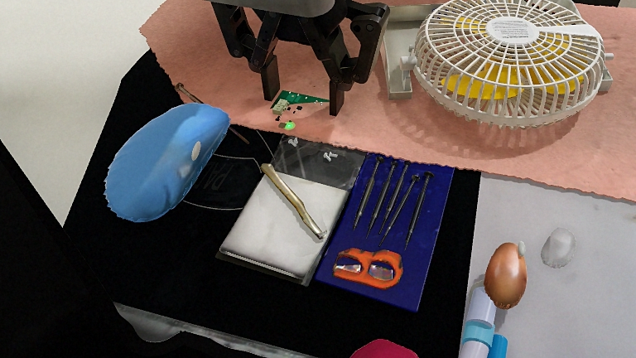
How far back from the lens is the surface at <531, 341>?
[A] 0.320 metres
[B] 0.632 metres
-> [A]
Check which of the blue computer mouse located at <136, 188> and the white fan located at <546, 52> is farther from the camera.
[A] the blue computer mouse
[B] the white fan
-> [B]
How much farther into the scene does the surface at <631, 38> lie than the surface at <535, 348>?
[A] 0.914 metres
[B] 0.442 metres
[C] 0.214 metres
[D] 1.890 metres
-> [C]
